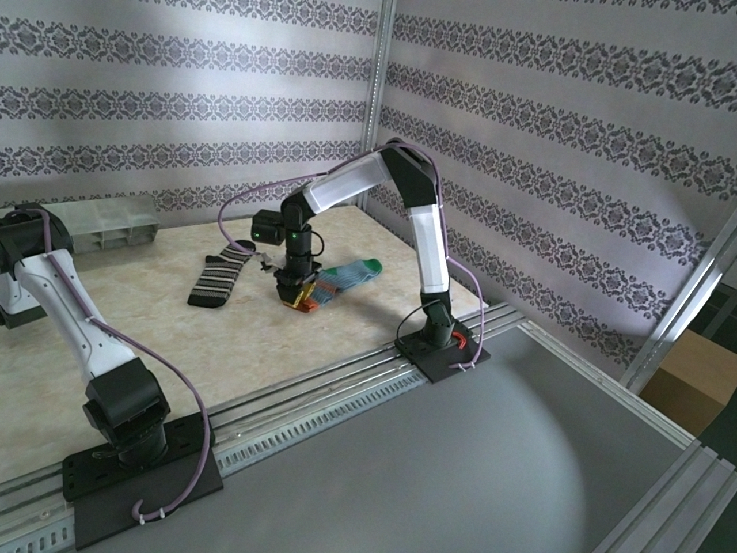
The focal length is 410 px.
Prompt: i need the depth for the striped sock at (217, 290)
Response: 992 mm from the camera.

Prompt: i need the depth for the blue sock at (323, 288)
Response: 1056 mm, roughly.

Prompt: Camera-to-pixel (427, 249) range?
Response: It's about 817 mm away.

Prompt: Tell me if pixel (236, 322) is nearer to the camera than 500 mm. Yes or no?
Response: No

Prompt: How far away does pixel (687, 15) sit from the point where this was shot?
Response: That's 713 mm.

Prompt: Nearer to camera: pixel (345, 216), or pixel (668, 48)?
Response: Pixel (668, 48) is closest.

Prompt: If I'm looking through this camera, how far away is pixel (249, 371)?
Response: Its depth is about 803 mm.

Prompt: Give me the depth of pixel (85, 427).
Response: Approximately 654 mm.

